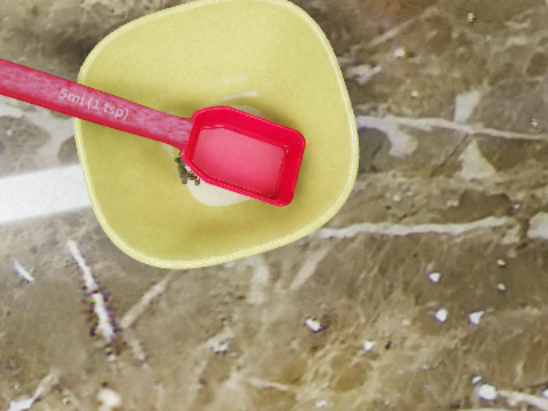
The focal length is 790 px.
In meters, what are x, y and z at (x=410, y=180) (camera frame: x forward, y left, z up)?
(0.301, -0.052, 0.009)

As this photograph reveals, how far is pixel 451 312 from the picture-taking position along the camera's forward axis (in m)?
0.288

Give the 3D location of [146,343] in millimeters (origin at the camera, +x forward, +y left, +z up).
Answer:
(296, 47, -51)

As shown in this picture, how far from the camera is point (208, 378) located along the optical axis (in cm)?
29.1

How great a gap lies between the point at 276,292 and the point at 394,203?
5.6cm

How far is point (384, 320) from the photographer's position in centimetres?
29.0

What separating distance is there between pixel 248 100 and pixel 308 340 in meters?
0.095

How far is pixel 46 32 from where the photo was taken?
330 millimetres

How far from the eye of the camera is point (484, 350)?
284mm

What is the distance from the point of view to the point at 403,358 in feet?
0.938

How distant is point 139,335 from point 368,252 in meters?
0.091

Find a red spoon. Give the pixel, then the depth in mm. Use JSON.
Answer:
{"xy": [274, 154], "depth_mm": 299}

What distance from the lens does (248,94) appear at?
12.19 inches

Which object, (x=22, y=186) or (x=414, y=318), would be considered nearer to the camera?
(x=414, y=318)

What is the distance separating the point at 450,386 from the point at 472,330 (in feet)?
0.072

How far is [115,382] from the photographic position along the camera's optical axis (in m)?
0.294

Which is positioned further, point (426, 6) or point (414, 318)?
point (426, 6)
